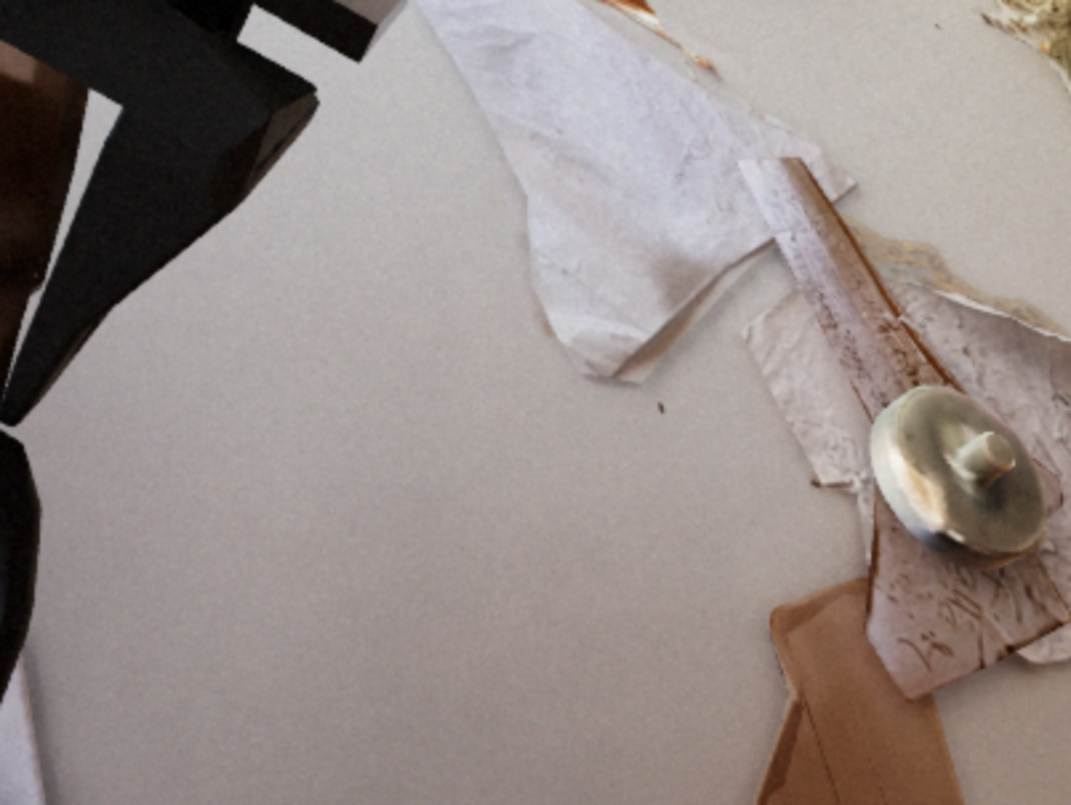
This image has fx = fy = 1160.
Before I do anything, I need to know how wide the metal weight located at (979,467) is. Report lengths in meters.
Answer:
About 0.069 metres.
